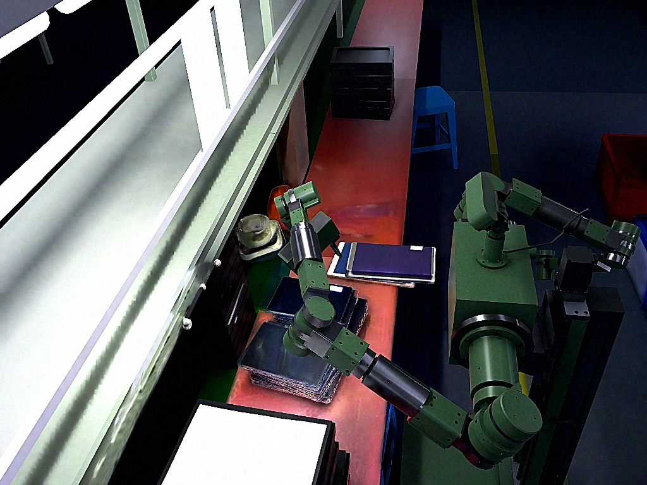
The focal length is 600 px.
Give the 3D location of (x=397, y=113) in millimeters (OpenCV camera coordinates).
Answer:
(368, -637, 2954)

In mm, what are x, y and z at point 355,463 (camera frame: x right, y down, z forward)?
(78, 542, 1460)

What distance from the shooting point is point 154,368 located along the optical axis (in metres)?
1.221

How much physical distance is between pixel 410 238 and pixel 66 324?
222.9cm

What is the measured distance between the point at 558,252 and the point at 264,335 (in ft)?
6.582

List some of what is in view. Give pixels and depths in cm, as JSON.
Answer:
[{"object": "black tray", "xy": [376, 86], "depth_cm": 280.9}]

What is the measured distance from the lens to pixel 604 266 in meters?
1.635

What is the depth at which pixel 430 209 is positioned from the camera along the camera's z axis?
11.368 ft

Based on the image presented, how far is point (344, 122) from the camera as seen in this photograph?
2.909 metres

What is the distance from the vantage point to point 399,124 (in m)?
2.862

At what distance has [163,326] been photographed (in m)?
1.283

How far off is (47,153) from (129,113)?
1.334 metres

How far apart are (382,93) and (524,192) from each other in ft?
4.563

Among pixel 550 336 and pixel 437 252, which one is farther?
pixel 437 252

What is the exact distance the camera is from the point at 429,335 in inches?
106.09

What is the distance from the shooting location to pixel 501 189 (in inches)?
62.80

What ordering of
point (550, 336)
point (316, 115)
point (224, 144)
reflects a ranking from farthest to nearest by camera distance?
point (316, 115) > point (224, 144) > point (550, 336)

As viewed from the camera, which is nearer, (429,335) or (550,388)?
(550,388)
